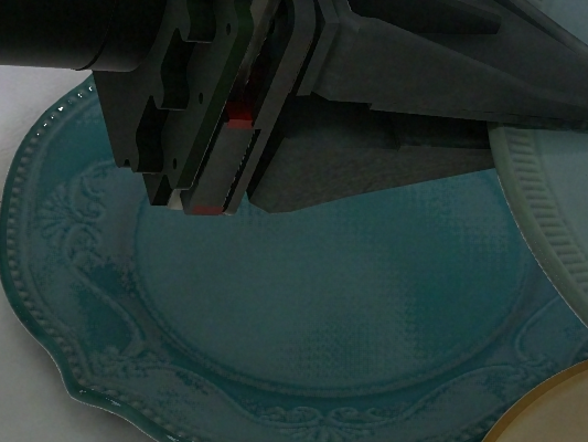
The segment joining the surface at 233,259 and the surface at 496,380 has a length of 10.2 cm.
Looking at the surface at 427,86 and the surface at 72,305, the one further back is the surface at 72,305.
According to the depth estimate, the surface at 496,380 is 78.3 cm from the camera.
